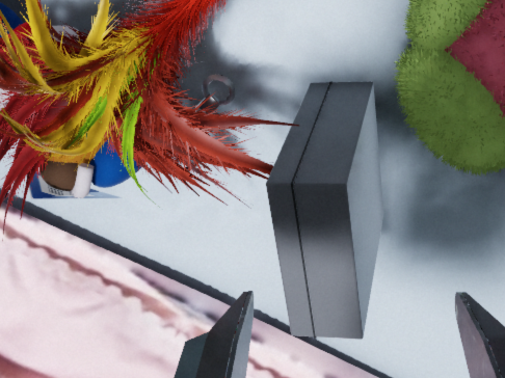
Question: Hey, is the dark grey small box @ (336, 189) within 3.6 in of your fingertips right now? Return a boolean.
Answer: true

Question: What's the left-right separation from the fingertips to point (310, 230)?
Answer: 1.3 cm left

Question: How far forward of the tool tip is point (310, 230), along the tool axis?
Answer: about 4.5 cm

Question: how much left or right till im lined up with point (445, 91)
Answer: 3.6 cm right

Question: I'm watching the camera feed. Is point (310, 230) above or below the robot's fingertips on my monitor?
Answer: above

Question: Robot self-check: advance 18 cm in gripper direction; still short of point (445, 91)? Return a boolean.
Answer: false

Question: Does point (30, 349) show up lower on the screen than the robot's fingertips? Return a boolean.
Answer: true

